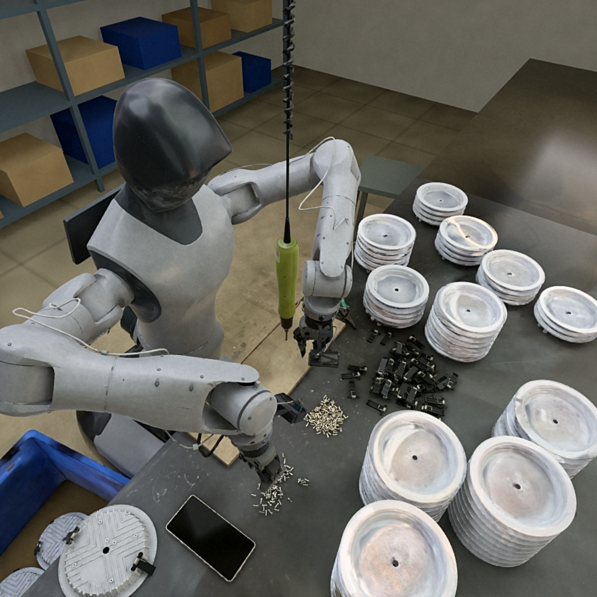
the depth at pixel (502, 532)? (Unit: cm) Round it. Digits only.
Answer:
76
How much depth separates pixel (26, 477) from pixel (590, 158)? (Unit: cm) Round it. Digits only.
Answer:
57
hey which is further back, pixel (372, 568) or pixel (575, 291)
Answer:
pixel (575, 291)
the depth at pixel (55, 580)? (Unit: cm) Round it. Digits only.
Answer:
82
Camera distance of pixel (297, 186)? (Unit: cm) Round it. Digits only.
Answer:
112
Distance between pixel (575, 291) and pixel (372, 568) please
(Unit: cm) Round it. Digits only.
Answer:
102
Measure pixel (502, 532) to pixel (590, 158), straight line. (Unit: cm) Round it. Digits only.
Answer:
190
